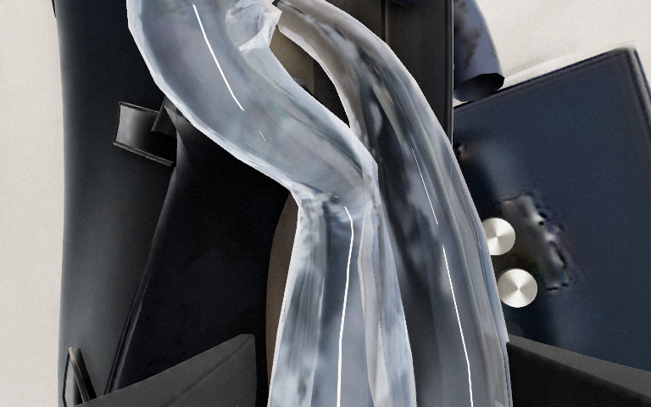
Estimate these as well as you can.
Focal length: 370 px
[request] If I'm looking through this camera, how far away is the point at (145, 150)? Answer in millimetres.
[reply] 143
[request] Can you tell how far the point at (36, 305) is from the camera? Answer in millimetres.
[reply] 247
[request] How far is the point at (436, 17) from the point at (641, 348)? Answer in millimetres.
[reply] 277
